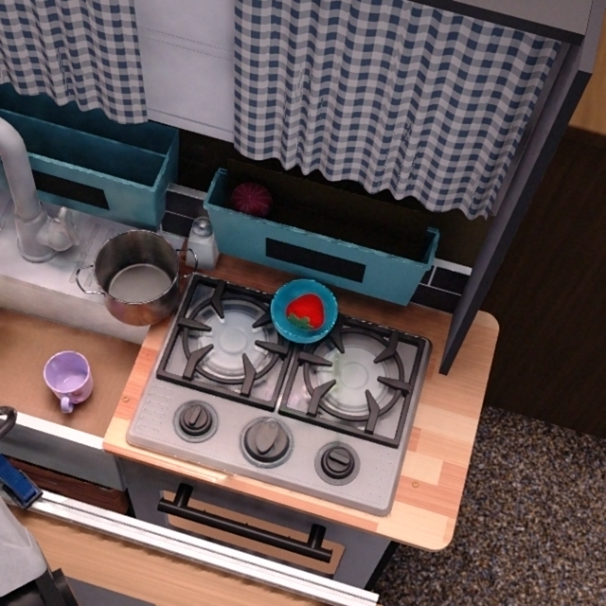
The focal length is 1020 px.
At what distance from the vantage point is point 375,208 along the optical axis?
1045 mm

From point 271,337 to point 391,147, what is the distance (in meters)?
0.303

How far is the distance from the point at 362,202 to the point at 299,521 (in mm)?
367

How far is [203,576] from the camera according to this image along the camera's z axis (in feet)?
3.434

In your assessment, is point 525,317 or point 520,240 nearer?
point 520,240

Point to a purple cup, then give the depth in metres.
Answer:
[72,369], 1.217 metres

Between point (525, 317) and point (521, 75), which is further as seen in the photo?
point (525, 317)

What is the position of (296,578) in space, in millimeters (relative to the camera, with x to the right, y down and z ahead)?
(-6, 280, 1038)

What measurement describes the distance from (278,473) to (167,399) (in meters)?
0.148

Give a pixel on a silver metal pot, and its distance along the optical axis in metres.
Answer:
[127,258], 1.189 metres

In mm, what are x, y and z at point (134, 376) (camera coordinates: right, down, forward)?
(-187, 82, 1135)

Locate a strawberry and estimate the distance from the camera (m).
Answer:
(304, 307), 1.113 m

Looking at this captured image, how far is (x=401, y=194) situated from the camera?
99.7 centimetres

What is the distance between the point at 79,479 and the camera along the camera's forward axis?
1312mm

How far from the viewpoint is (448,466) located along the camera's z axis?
1.111 m

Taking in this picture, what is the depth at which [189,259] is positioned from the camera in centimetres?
118.9

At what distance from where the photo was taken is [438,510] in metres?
1.088

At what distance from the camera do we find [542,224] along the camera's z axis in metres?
1.238

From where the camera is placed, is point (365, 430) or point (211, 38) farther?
point (365, 430)

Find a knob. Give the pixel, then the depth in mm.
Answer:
(273,441), 1075 mm

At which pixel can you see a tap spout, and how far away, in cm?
(20, 165), 104.4 cm

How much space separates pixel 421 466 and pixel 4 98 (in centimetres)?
61.5

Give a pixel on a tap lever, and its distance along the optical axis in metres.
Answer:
[58, 240], 1.151 metres
